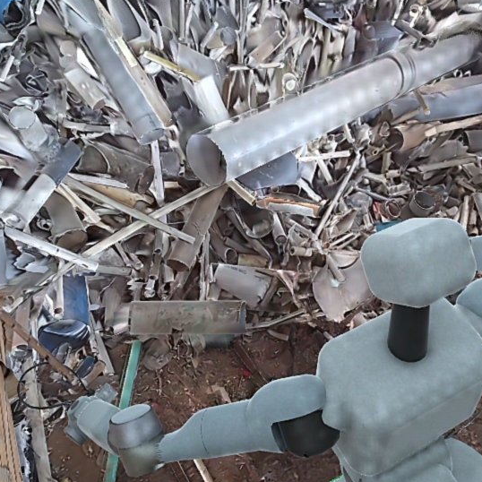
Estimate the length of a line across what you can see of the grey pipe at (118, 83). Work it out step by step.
Physical size: about 42.0 cm
Edges: (87, 32), (154, 140)
Size in the image = sqrt((154 - 87)^2 + (140 - 32)^2) = 127 px
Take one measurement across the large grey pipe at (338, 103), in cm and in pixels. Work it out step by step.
Physical size: about 17.4 cm
Edges: (326, 78), (348, 122)
Size in the image = sqrt((348 - 326)^2 + (122 - 78)^2) = 49 px
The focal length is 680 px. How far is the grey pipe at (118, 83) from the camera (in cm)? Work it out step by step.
Depth = focal length * physical size / size in the image = 680 * 42.0 / 127 = 224.9 cm
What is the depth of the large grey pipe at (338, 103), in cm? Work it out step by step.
Depth = focal length * physical size / size in the image = 680 * 17.4 / 49 = 241.5 cm
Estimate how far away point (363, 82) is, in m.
2.37
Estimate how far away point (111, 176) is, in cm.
215.4
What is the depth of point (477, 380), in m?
1.22
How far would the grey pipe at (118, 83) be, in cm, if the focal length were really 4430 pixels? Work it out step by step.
Depth = focal length * physical size / size in the image = 4430 * 42.0 / 127 = 1465.0 cm
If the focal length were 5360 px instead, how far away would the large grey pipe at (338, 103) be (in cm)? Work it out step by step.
Depth = focal length * physical size / size in the image = 5360 * 17.4 / 49 = 1903.3 cm
